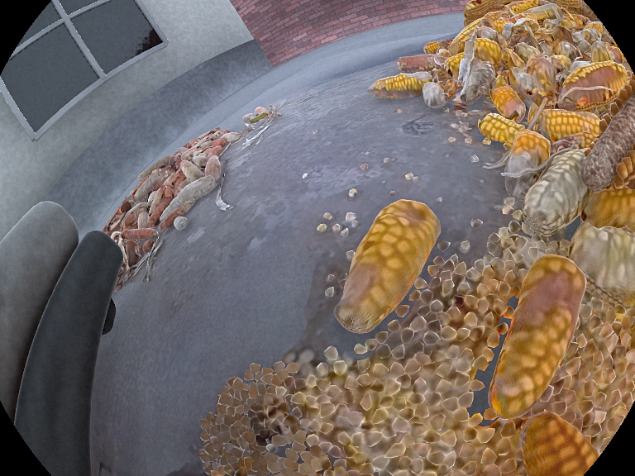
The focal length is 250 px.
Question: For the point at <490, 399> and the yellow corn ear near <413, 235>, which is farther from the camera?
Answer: the yellow corn ear near <413, 235>

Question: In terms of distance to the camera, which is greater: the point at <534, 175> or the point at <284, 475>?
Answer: the point at <534, 175>

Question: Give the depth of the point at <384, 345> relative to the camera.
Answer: about 11 cm

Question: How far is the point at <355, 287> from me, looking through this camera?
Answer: about 11 cm

